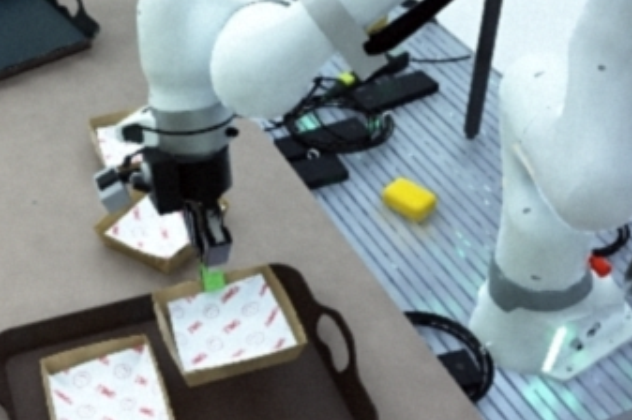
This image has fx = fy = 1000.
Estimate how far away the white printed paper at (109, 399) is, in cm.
111.2
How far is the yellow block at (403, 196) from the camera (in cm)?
155.1
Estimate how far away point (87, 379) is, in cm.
116.0
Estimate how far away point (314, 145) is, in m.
1.651
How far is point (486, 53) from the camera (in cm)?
156.7
